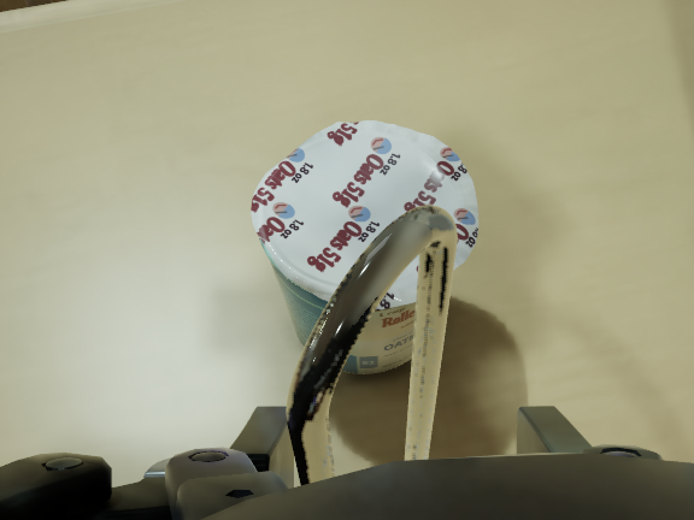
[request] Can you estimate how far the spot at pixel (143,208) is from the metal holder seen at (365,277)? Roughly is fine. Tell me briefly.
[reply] Roughly 0.38m.
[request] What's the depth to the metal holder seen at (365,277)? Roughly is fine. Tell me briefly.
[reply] Maybe 0.10m.
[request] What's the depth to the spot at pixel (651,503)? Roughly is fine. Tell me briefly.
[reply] The camera is 0.03m from the spot at pixel (651,503).
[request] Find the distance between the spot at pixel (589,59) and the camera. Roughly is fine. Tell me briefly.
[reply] Close to 0.52m.
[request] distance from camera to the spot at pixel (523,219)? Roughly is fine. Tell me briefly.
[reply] It's about 0.46m away.
